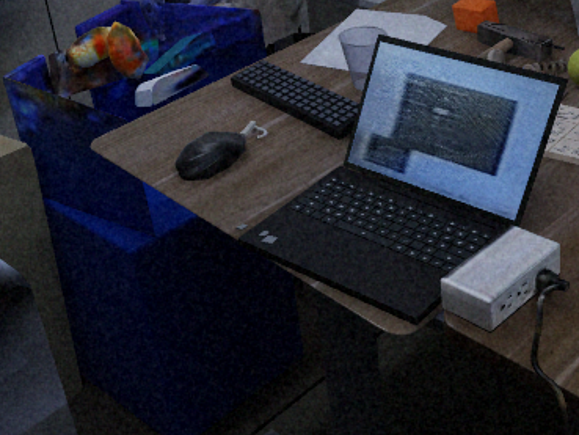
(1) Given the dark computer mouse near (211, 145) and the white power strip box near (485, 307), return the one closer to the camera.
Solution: The white power strip box.
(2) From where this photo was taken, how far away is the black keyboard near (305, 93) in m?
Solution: Approx. 1.69 m.
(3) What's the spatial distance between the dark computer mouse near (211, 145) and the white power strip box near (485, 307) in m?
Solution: Approx. 0.62 m.
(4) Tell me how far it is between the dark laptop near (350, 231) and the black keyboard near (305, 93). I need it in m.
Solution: Approx. 0.42 m.
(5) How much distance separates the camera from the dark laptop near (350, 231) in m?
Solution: Approx. 1.34 m.
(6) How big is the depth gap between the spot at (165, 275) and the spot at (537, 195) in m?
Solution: Approx. 0.60 m.
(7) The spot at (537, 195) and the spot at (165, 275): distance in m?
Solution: Approx. 0.87 m.
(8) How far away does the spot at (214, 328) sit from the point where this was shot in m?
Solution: Approx. 2.14 m.
